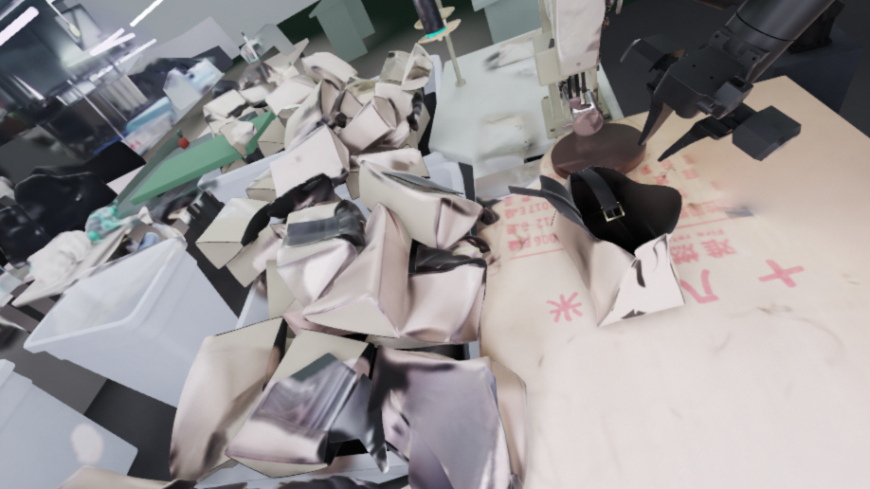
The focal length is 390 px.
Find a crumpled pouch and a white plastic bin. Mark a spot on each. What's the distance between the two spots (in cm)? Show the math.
Crumpled pouch: pixel (334, 403), depth ≈ 63.2 cm
White plastic bin: pixel (159, 320), depth ≈ 161.9 cm
Offset in the image plane ≈ 88.1 cm
Depth offset = 161.9 - 63.2 = 98.7 cm
Distance = √(offset in the image plane² + depth offset²) = √(88.1² + 98.7²) = 132.3 cm
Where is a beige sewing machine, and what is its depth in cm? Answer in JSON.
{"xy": [564, 64], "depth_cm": 70.5}
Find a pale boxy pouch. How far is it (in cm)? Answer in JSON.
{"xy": [293, 171], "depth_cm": 105.1}
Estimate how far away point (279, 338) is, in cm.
83.1
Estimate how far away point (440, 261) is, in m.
0.751
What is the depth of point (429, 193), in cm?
79.2
